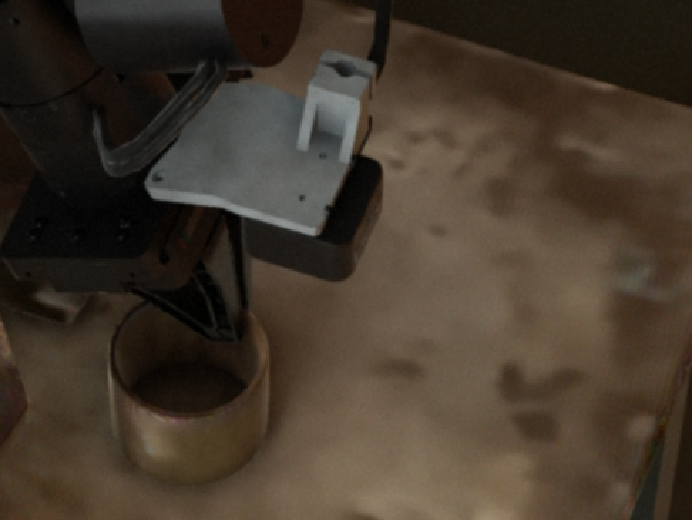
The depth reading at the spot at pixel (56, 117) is 1.5 metres.
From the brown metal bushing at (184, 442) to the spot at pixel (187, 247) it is 0.1 metres.
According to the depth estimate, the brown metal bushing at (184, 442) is 1.6 metres from the camera.
